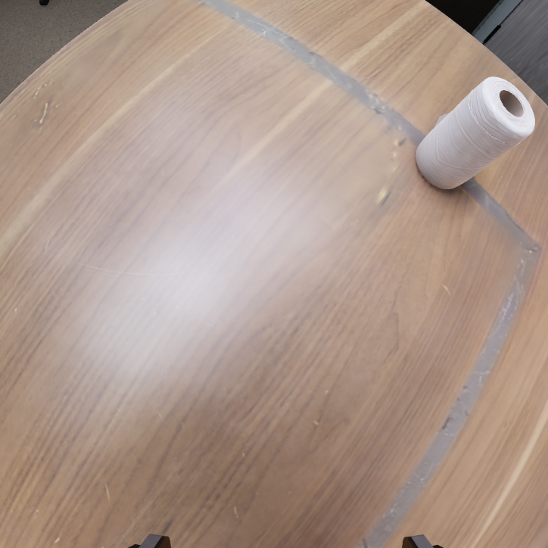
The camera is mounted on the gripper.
Q1. distance the spot at (406,384) and the white roll at (482,124)
Reply in plain English.
A1. It comes to 7.4 inches.

Q2. Less than 6 inches between the lens and the spot at (390,315)? Answer yes or no.
A2. No.

Q3. From the camera's viewpoint, is the spot at (406,384) closer in than the spot at (146,524)? Answer yes or no.
A3. No.

Q4. Camera-wise, the spot at (68,312) or the spot at (403,58), which is closer? Reply in plain English.
A4. The spot at (68,312) is in front.

Q5. How far from the camera would you say the white roll at (482,124) is? Reply in plain English.
A5. The depth is 8.1 inches.

Q6. distance from camera to the spot at (326,157)? Reply in plain English.
A6. It's about 10.9 inches away.

